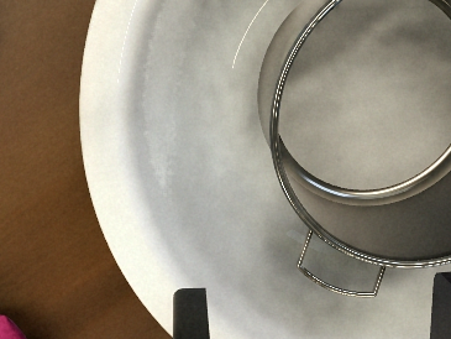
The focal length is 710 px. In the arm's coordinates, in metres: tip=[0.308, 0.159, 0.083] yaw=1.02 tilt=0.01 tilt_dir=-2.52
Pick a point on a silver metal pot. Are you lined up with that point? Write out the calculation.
Silver metal pot: pixel (440, 209)
Where the gripper would land: (260, 181)
Gap right in the picture ≈ 0.064 m
Gap up in the picture ≈ -0.007 m
Picture right, in the arm's axes = (cos(yaw), sin(yaw)) = (cos(1.02), sin(1.02)) = (0.523, 0.852)
Picture up, in the arm's axes = (-sin(yaw), cos(yaw)) = (-0.852, 0.523)
Move = gap right · picture right + gap up · picture up = 0.064 · (0.523, 0.852) + (-0.007) · (-0.852, 0.523) = (0.039, 0.051) m
Target = tip + move = (0.308, 0.159) + (0.039, 0.051) = (0.347, 0.210) m
Length of the move = √(0.039² + 0.051²) = 0.064 m
Lined up (within 0.02 m)? 0.064 ≥ 0.02, so no
